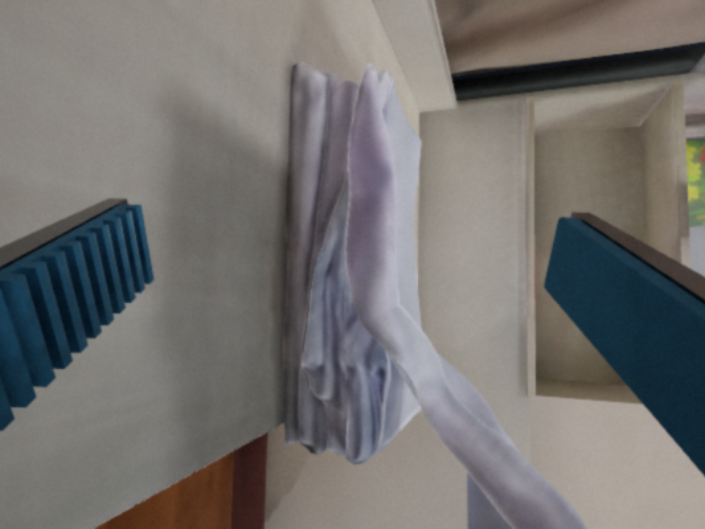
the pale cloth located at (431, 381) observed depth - 196 mm.
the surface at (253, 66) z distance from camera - 375 mm.
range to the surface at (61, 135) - 212 mm.
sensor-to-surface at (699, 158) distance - 1020 mm.
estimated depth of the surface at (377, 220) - 206 mm.
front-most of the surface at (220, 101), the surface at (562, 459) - The surface at (220, 101).
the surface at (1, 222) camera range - 187 mm.
